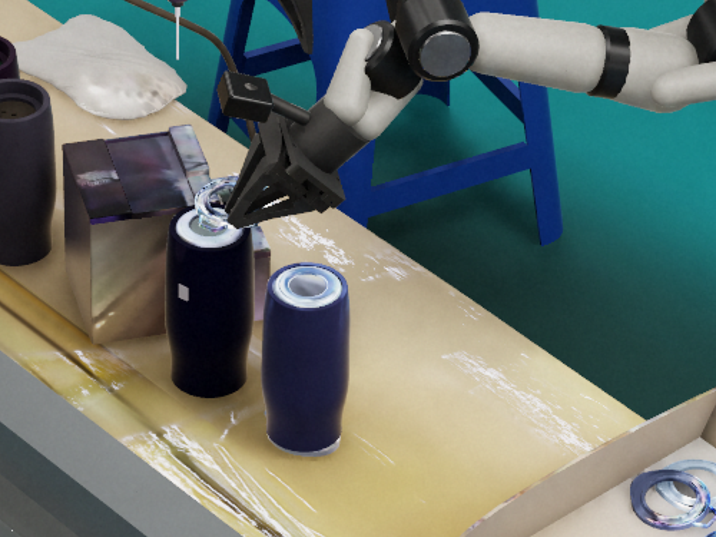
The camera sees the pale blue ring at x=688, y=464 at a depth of 3.44 meters.
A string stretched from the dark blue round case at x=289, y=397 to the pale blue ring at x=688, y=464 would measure 0.37 meters.
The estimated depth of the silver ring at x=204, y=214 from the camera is 3.41 meters.
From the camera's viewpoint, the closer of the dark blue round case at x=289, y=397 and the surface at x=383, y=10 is the dark blue round case at x=289, y=397.
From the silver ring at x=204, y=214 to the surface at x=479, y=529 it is 0.38 meters.
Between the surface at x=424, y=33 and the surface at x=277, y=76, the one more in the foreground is the surface at x=424, y=33.
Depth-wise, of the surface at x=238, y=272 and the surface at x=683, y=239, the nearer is the surface at x=238, y=272.
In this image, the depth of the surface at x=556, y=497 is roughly 3.37 meters.
